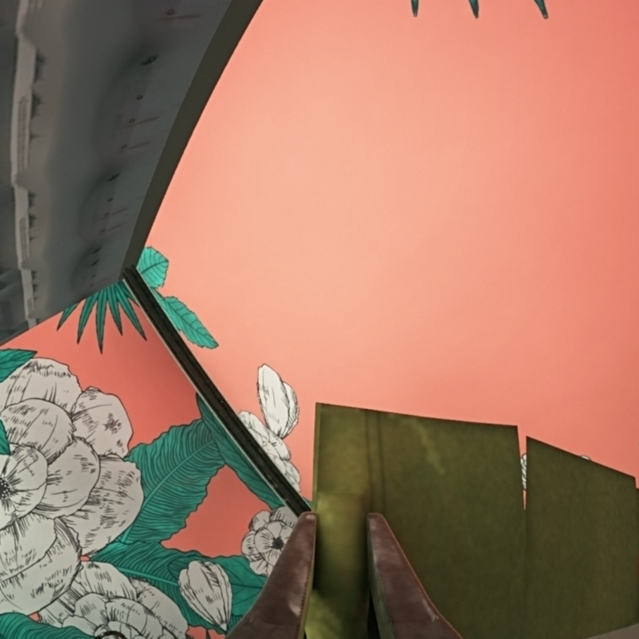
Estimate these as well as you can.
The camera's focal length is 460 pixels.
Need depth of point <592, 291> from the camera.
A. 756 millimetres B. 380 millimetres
B.
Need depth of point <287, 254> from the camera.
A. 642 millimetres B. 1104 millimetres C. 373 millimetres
A.
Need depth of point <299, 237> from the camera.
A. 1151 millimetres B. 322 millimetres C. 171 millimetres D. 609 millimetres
D.
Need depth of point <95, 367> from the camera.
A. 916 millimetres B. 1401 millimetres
A.
